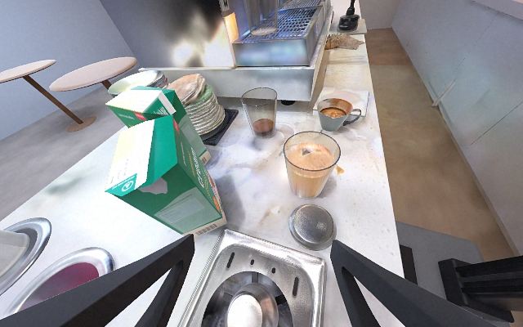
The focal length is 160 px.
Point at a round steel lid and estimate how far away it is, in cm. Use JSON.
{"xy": [322, 230], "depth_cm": 23.0}
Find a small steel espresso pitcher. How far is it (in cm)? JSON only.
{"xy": [332, 114], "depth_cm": 36.9}
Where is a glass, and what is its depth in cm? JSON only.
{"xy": [258, 109], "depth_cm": 32.0}
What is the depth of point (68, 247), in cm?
27.7
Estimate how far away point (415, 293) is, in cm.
5.4
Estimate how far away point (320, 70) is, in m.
0.592
